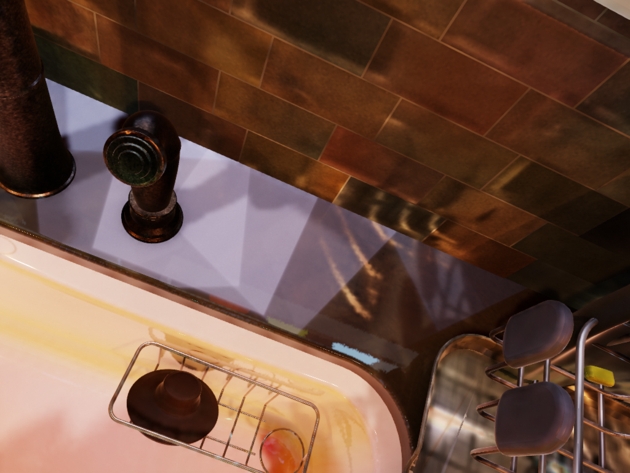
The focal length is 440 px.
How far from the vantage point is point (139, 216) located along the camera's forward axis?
333mm

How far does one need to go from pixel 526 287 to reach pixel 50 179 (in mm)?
449

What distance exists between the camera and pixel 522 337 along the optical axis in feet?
0.97

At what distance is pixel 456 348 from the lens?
384mm

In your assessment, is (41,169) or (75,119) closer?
(41,169)

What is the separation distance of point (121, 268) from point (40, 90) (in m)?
0.13

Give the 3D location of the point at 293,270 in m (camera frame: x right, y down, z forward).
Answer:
(-0.018, 0.029, 0.386)

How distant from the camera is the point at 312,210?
16.55 inches

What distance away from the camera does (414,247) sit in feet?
1.44

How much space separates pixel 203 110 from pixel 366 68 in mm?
150

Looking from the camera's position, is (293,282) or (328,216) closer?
(293,282)

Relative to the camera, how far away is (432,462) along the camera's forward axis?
338 millimetres

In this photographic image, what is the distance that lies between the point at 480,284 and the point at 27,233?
1.311 ft

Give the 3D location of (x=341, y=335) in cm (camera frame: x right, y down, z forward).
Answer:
(2.2, 8.3, 37.1)

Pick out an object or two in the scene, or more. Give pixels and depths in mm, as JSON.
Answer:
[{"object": "side sprayer", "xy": [146, 135], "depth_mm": 241}, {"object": "wire sink caddy", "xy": [211, 456], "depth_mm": 365}]

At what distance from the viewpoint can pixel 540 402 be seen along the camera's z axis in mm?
251

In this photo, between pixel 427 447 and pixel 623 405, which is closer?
pixel 427 447

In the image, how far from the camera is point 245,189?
40.8 cm
